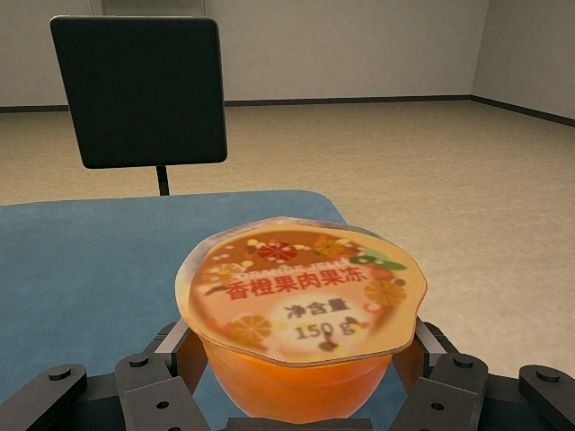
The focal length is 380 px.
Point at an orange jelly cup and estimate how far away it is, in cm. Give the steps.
Location: (314, 316)
Opposite edges: (177, 303), (413, 337)
Span in the image = √((413 - 177)² + (337 - 303)²) = 238 px
Actual span ≈ 7.4 cm
Distance = focal length × actual span / span in the image = 380 × 7.4 / 238 = 11.8 cm
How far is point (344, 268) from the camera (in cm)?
14.3
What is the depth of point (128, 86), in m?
1.07
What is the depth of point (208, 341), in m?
0.11
